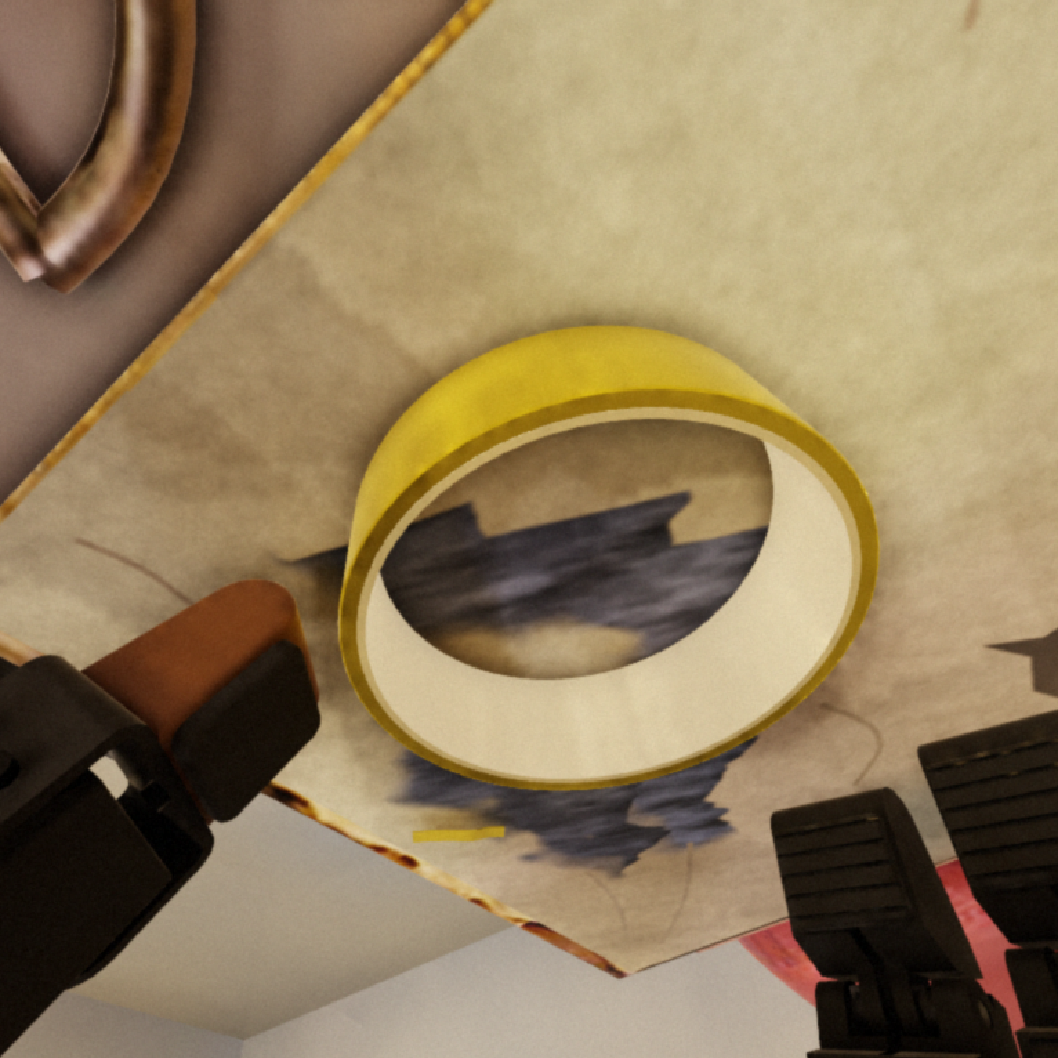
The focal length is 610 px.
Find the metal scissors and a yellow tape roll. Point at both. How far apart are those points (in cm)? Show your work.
Metal scissors: pixel (46, 232), depth: about 8.1 cm
Yellow tape roll: pixel (551, 386), depth: about 7.4 cm
Difference across the image: about 6.9 cm
Depth difference = 8.1 - 7.4 = 0.7 cm
Total distance = sqrt(difference across the image^2 + depth difference^2) = sqrt(6.9^2 + 0.7^2) = 6.9 cm
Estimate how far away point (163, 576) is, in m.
0.112
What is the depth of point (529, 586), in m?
0.118
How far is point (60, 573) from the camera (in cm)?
11.1
